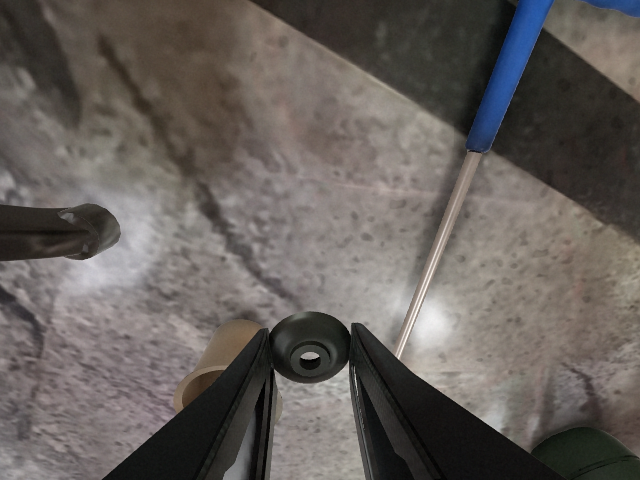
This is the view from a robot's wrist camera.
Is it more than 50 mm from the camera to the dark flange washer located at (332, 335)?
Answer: Yes.
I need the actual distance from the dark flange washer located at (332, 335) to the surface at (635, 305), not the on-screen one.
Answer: 245 mm.
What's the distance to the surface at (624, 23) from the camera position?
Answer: 128 mm.
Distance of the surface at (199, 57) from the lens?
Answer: 122 mm.
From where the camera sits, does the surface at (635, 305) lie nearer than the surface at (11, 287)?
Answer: No.
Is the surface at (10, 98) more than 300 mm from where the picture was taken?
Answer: No.
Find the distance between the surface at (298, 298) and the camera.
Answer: 175 mm.
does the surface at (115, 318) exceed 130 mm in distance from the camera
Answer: Yes.
